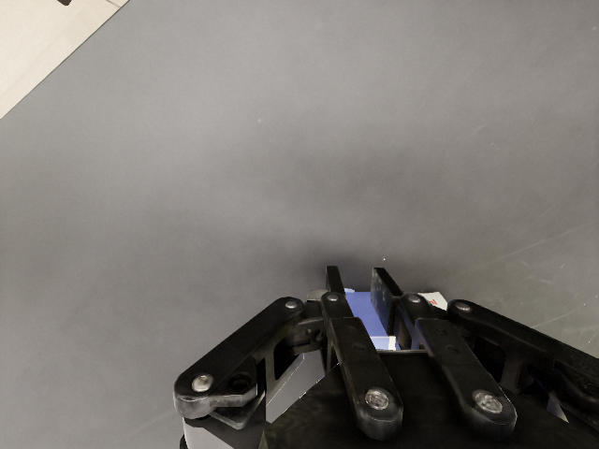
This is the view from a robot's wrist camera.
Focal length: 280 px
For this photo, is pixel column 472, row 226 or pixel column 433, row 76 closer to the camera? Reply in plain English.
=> In this photo, of pixel column 472, row 226 and pixel column 433, row 76, the one closer to the camera is pixel column 433, row 76.
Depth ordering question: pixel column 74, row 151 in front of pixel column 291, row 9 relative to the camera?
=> nope
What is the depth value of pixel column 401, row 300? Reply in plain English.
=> The camera is separated from pixel column 401, row 300 by 122 mm.
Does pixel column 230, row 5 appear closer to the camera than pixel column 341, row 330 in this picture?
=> nope
